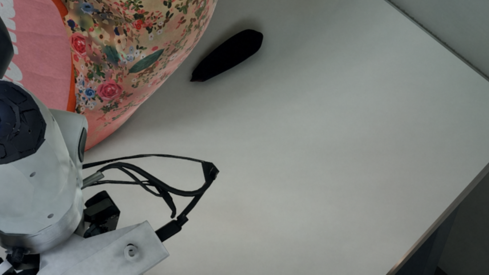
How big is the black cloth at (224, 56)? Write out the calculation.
Real size ≈ 11.6 cm
Endpoints: (190, 80), (261, 32)
Size in pixels = √((261 - 190)² + (80 - 32)²) = 86 px
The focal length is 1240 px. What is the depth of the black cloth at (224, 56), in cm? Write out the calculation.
Depth = focal length · real size / size in pixels = 1240 · 11.6 / 86 = 167.3 cm
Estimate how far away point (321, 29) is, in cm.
171.1
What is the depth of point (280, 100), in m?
1.66
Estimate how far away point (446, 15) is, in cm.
165.7
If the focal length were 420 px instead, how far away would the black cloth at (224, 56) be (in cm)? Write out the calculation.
Depth = focal length · real size / size in pixels = 420 · 11.6 / 86 = 56.7 cm
